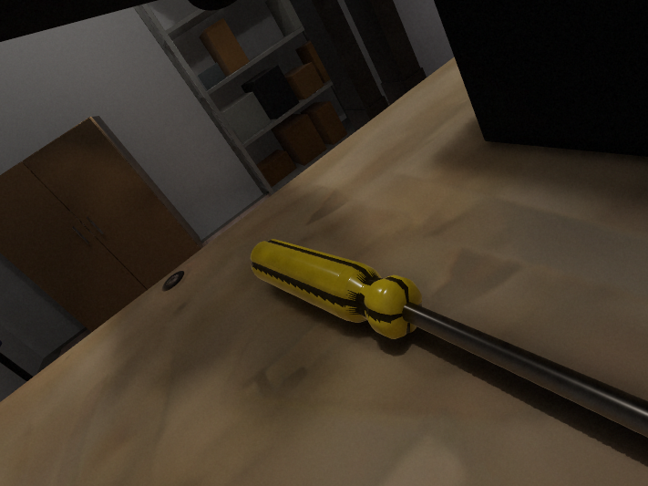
Input: how far the surface at (86, 485) from the surface at (44, 387)
Output: Measured point to point, the surface at (86, 485) and the surface at (44, 387) are 8.8 centimetres apart.
Input: What's the length of the vector from the surface at (402, 28) to the surface at (480, 50)?
Output: The distance from the surface at (402, 28) to the surface at (480, 50) is 60.3 centimetres.
Input: Could you work out the distance between the surface at (257, 222) and the surface at (182, 358)?
Output: The straight-line distance between the surface at (257, 222) and the surface at (182, 358) is 8.1 centimetres.
Input: Which one is deeper in the image, the surface at (402, 28) or the surface at (480, 50)?
Output: Of the surface at (480, 50) and the surface at (402, 28), the one sitting further away is the surface at (402, 28).
